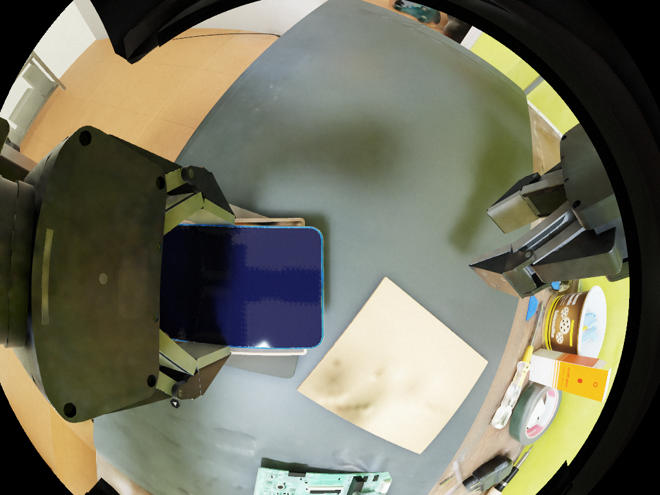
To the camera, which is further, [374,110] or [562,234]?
[374,110]

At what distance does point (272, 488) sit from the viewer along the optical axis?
0.494 ft

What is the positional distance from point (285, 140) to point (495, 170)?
0.845 ft

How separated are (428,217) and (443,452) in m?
0.27

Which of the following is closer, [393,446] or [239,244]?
[239,244]

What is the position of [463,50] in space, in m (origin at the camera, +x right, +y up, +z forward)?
(0.243, 0.357, 0.297)

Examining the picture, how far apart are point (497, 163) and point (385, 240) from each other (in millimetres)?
203

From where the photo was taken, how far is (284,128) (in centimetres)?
22.1

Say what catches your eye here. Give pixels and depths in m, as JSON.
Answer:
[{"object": "screwdriver", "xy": [506, 412], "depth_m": 0.193}, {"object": "tan card", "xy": [385, 354], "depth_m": 0.198}, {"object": "pale blue plastic bracket", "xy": [590, 319], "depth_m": 0.193}, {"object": "small orange white box", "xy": [550, 372], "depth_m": 0.189}, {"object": "black charger", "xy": [492, 471], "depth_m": 0.175}]

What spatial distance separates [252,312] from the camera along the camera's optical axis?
14.3 centimetres

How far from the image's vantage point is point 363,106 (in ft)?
0.78

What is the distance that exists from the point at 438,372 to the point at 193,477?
0.29 meters

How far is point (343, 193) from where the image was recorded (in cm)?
21.9

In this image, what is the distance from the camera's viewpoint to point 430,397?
0.646ft

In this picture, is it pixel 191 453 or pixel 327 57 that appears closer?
pixel 191 453

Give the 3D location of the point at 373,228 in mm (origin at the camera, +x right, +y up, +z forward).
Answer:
(39, 17, 218)

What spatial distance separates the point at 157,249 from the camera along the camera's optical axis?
0.231 ft

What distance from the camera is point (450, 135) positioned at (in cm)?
25.0
